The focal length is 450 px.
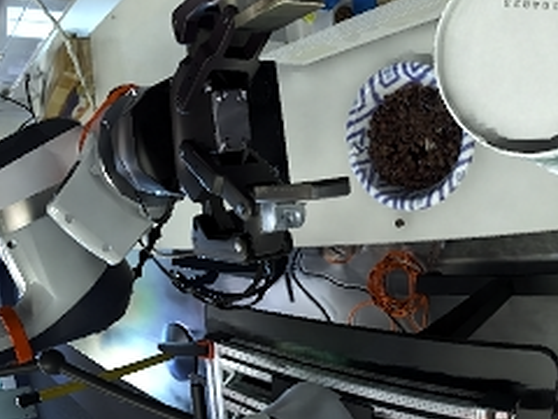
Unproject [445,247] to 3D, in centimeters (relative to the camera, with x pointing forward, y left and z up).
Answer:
(133.8, -52.2, -12.5)

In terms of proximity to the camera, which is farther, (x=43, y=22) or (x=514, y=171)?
(x=43, y=22)

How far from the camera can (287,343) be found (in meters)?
0.64

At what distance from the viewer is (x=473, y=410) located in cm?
39.9

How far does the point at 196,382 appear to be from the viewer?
0.81 meters

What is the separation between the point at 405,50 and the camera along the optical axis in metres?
0.46

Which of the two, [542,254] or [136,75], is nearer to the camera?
[136,75]

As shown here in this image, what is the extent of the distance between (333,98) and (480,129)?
42.9cm

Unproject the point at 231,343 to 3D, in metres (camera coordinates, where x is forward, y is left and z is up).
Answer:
(0.711, 0.075, -0.221)

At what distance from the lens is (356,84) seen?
0.51m

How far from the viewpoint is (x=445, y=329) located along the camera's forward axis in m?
0.80

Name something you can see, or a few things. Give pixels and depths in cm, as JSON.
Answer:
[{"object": "paper cup", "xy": [526, 66], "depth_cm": 11.1}, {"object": "patterned bowl", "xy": [363, 154], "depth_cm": 48.3}]

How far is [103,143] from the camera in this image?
284 millimetres

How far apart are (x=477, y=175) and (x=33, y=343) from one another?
0.43 meters

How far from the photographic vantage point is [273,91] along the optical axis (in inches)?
13.23

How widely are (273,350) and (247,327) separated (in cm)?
6.7

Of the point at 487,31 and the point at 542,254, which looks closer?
the point at 487,31

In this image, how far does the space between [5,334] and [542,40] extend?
0.36 m
